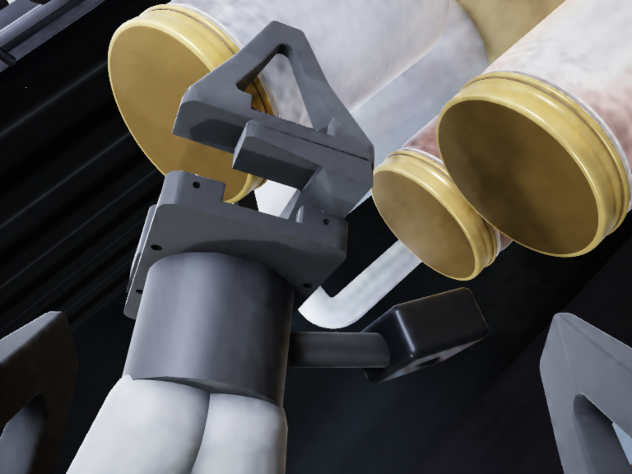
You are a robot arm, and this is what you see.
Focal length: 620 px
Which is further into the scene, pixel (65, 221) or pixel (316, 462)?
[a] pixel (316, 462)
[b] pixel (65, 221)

[a] pixel (316, 462)

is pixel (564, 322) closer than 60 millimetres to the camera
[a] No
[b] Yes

[a] No

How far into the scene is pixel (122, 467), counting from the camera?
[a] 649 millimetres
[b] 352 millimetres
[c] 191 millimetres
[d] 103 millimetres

[c] 191 millimetres

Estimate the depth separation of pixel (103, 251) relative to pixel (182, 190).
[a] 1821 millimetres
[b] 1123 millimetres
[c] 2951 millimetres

[b] 1123 millimetres

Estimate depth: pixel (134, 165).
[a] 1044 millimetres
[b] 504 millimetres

[a] 1044 millimetres

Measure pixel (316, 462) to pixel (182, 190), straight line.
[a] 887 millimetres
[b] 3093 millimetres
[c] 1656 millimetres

[c] 1656 millimetres

